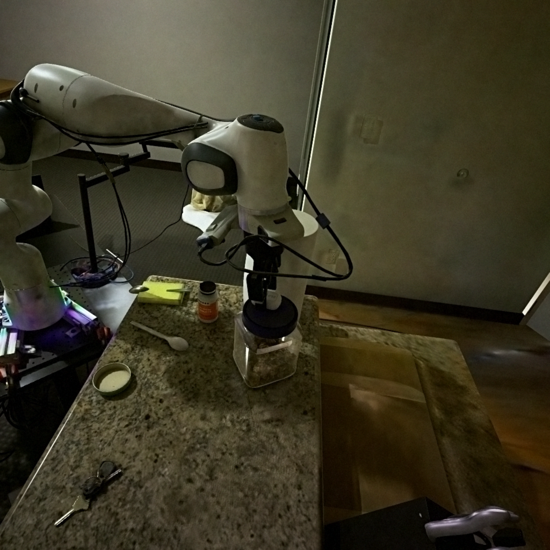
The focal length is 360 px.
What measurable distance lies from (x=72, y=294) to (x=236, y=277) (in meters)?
1.446

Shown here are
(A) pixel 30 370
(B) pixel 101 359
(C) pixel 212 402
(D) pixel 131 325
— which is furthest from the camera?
(A) pixel 30 370

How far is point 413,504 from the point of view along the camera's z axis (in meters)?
0.564

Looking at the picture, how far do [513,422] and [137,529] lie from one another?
6.691ft

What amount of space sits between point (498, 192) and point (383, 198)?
618 mm

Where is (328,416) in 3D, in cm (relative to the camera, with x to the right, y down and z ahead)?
(12.9, 33.7, 86.8)

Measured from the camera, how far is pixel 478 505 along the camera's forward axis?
2.489 feet

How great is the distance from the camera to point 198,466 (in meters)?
0.656

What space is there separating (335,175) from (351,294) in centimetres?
86.8

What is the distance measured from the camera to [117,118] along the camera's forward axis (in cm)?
62.0

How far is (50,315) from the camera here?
1076 millimetres

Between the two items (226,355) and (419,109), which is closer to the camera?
(226,355)

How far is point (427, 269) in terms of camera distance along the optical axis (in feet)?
7.761

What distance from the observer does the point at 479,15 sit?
1.569 metres

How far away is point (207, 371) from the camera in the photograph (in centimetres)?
82.1

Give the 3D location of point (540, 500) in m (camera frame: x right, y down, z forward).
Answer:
(1.180, 1.001, 1.620)

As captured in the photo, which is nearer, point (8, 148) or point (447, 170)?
point (8, 148)
